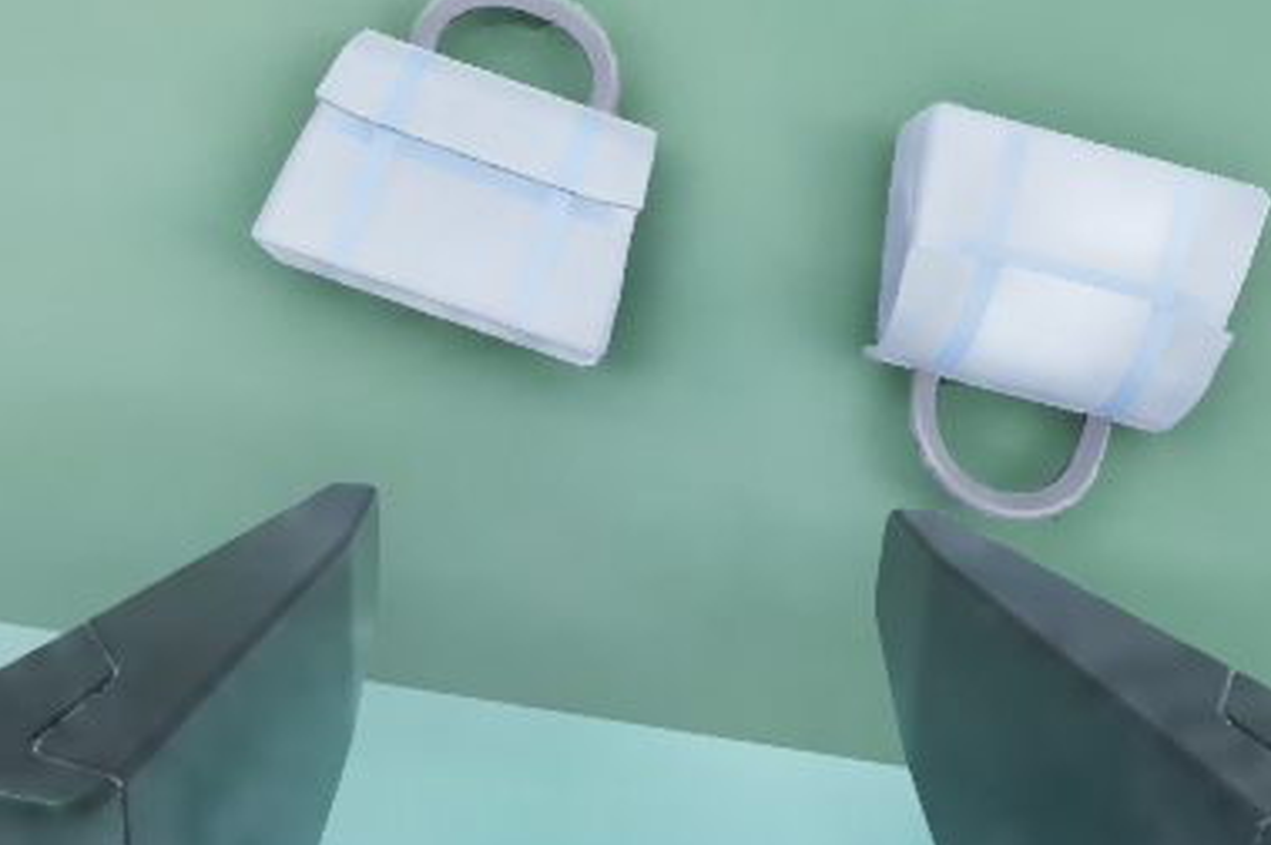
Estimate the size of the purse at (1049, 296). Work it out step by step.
True size ≈ 5.0 cm
Edges: (990, 516), (1091, 141)
Apparent size = √((1091 − 990)² + (516 − 141)²) = 388 px
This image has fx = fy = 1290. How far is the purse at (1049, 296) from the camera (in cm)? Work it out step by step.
Distance from the camera = focal length × true size / apparent size = 1290 × 5.0 / 388 = 16.6 cm
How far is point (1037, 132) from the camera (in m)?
0.16
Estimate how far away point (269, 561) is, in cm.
8.8
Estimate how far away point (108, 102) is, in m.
0.17
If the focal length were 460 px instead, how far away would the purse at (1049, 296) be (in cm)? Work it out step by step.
Distance from the camera = focal length × true size / apparent size = 460 × 5.0 / 388 = 5.9 cm
